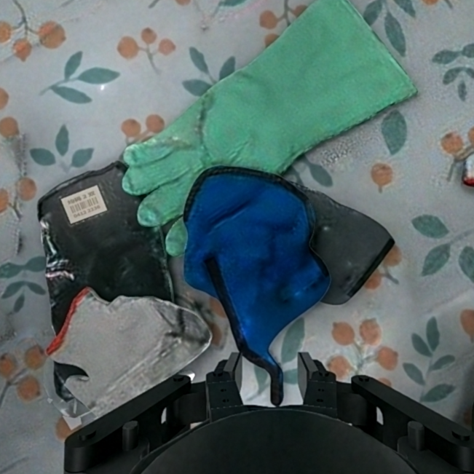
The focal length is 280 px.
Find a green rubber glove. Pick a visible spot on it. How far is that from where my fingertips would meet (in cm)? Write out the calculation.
Where the fingertips would meet: at (269, 370), depth: about 18.0 cm
Green rubber glove: at (348, 60), depth: about 26.9 cm
Ahead = object depth - fingertip depth = 26.9 - 18.0 = 8.9 cm
Right of the fingertips: about 7.7 cm
Down from the fingertips: about -26.1 cm
Total distance = sqrt(ahead^2 + right^2 + down^2) = sqrt(8.9^2 + 7.7^2 + (-26.1)^2) = 28.6 cm
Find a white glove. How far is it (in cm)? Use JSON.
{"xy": [120, 370], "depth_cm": 23.6}
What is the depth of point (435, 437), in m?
0.093
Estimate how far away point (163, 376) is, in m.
0.235
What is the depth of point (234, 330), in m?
0.255
